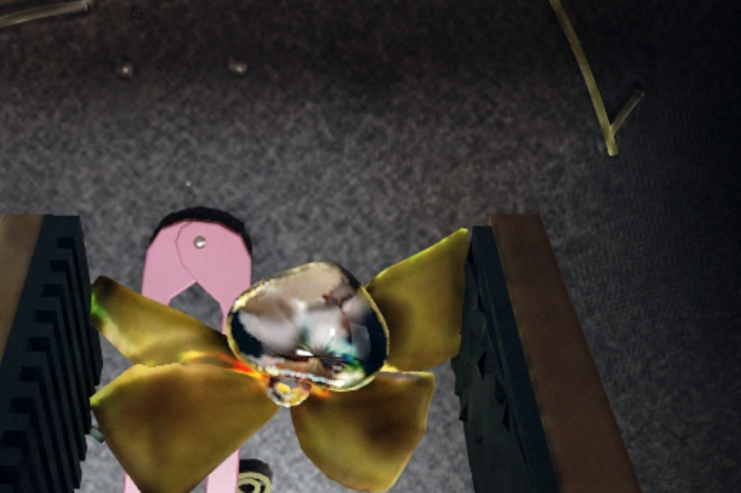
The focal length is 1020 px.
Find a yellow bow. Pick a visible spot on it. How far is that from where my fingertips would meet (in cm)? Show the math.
Where the fingertips would meet: pixel (272, 294), depth ≈ 12.5 cm
Yellow bow: pixel (173, 417), depth ≈ 11.9 cm
Ahead = object depth − fingertip depth = 11.9 − 12.5 = -0.6 cm
Right of the fingertips ≈ -1.1 cm
Down from the fingertips ≈ 1.4 cm
Total distance = √(ahead² + right² + down²) = √((-0.6)² + (-1.1)² + 1.4²) = 1.9 cm
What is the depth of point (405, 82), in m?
0.206
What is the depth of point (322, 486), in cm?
21.7
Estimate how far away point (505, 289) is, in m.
0.108
